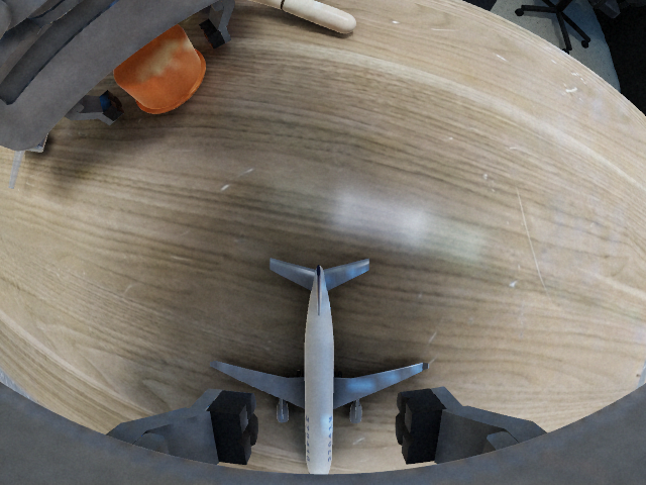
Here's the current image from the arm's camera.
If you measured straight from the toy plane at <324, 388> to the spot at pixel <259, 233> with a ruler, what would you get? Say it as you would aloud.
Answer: Nine centimetres
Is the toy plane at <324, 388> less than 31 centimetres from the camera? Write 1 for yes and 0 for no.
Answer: 1
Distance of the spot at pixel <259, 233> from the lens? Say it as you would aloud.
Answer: Seventeen centimetres
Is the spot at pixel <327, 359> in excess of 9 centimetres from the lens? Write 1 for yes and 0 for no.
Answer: 1
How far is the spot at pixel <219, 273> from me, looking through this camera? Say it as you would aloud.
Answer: Seventeen centimetres
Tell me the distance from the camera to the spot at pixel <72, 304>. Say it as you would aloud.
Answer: Seventeen centimetres
